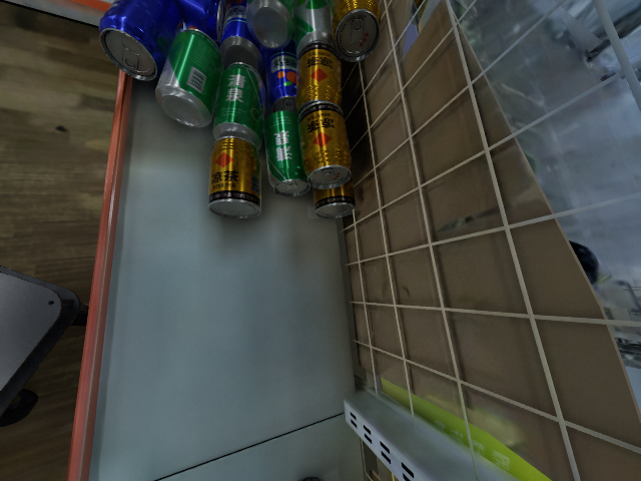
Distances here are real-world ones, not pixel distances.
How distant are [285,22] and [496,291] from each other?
409 mm

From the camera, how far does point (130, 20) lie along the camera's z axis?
0.810 ft

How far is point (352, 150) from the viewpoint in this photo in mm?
369

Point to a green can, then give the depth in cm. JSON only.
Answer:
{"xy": [188, 101], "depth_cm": 27.1}

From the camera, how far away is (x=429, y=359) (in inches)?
8.99

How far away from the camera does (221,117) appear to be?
281 mm

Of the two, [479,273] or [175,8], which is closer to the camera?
[479,273]

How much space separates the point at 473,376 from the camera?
0.187 meters

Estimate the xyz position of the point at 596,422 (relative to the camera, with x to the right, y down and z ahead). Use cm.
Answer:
(15.9, 10.5, 12.4)

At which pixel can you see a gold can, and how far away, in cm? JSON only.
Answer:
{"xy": [324, 134], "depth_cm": 26.2}

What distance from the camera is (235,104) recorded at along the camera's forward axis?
0.285m

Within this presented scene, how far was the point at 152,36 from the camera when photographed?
0.861 ft

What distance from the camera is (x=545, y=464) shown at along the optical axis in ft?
0.474

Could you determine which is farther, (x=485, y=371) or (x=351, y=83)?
(x=351, y=83)

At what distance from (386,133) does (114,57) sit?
35.7cm

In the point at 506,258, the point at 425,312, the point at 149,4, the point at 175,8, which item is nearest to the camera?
the point at 506,258

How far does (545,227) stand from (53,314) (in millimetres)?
1056

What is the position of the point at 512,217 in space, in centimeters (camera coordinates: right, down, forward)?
(14.3, -1.7, 16.0)

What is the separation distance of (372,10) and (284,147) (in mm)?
194
